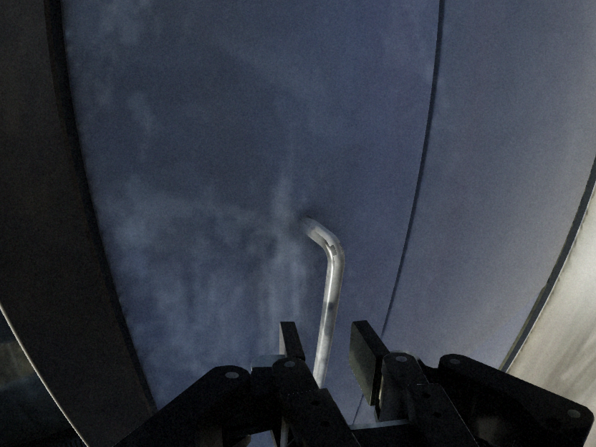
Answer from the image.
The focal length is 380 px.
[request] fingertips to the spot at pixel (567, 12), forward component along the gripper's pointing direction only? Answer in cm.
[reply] 8.6cm or so.
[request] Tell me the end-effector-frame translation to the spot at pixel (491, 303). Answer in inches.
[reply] In the end effector's own frame, reaching the spot at pixel (491, 303) takes a move of 10.2in to the right, 2.8in down and 8.6in forward.
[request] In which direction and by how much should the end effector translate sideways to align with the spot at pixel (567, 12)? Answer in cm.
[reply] For the spot at pixel (567, 12): 24.6cm to the right.
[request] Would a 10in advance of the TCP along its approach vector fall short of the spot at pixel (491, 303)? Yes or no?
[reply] no
